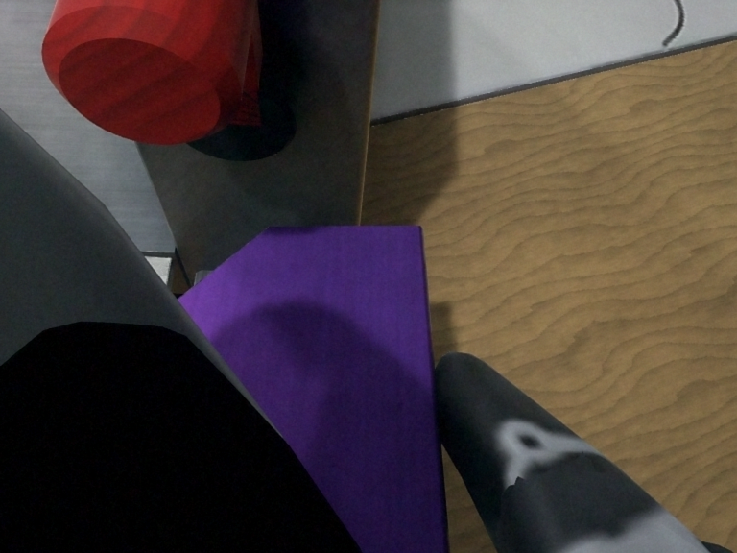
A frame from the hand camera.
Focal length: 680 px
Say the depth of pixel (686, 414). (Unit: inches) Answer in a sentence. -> The camera is 8.4 inches from pixel (686, 414).
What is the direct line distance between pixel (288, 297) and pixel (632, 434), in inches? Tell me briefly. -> ~5.7 inches
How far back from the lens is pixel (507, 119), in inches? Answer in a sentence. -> I'd say 10.3 inches.
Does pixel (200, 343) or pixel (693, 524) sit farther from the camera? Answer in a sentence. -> Pixel (693, 524) lies farther out.
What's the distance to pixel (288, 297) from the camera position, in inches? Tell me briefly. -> 4.4 inches or so.
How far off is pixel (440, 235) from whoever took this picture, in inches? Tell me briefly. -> 9.3 inches from the camera.
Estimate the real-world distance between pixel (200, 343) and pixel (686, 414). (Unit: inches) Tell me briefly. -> Best guess: 8.9 inches.
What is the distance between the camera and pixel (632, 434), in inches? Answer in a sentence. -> The camera is 8.3 inches from pixel (632, 434).
